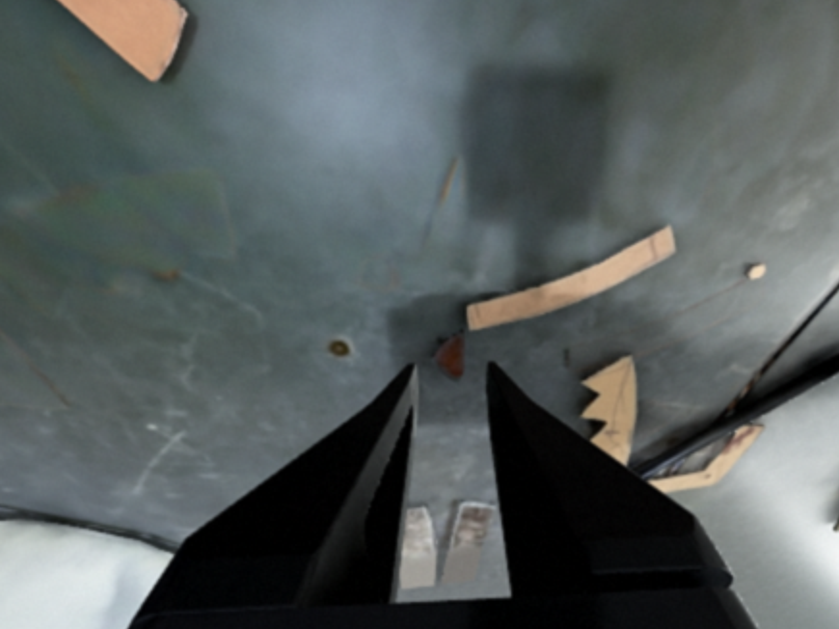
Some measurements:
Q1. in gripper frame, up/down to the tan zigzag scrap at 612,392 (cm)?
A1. down: 3.5

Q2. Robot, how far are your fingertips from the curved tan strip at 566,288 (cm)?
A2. 5.7

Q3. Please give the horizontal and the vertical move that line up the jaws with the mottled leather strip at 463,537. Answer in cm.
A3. right: 0.4, down: 16.6

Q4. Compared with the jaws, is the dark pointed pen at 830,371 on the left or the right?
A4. right

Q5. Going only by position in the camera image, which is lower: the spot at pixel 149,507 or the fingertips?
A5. the spot at pixel 149,507

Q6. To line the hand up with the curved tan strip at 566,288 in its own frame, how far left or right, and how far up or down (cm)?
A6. right: 4.7, up: 2.4

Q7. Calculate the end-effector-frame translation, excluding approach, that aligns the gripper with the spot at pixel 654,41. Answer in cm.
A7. right: 6.2, up: 10.3

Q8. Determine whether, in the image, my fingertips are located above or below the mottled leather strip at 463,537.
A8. above

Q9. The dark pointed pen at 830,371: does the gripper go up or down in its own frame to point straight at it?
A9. down

